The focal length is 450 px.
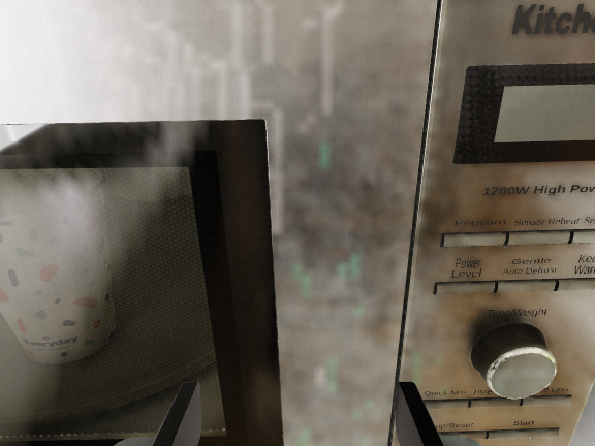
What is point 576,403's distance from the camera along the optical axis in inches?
7.78

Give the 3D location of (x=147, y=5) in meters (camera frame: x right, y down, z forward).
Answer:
(-0.040, -0.059, 0.121)

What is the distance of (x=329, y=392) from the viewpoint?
19.2 cm

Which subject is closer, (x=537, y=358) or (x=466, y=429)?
(x=537, y=358)

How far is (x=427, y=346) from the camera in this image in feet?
0.592

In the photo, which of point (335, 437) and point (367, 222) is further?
point (335, 437)

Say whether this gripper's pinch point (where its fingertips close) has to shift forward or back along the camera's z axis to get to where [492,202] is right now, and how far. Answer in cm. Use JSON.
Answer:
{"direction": "back", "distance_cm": 2.2}

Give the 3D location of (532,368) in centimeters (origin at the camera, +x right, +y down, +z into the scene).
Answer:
(8.9, 5.5, 16.8)

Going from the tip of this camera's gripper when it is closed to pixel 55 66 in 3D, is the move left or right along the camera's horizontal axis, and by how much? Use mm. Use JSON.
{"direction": "left", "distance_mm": 69}

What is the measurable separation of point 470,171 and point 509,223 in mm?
26

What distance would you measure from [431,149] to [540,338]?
0.091m

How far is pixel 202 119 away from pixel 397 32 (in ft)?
0.202

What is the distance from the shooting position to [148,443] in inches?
5.23

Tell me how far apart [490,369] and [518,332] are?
0.058 feet

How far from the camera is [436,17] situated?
0.413 ft

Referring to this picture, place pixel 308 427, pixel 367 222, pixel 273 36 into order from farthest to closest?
pixel 308 427
pixel 367 222
pixel 273 36

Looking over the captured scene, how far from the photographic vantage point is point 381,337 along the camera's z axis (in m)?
0.178

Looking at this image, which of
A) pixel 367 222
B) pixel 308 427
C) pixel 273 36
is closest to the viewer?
pixel 273 36

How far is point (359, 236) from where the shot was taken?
156 mm

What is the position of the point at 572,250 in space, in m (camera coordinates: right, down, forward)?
(0.099, 0.010, 0.160)

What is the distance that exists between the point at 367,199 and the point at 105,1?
0.095m

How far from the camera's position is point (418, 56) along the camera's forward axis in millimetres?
128

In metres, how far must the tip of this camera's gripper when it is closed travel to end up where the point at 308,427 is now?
0.041

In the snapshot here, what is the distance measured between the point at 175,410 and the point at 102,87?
10.2 centimetres

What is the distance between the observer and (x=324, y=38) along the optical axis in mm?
126

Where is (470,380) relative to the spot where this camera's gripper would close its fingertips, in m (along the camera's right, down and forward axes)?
(0.073, 0.002, 0.018)

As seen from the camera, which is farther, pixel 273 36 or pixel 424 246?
pixel 424 246
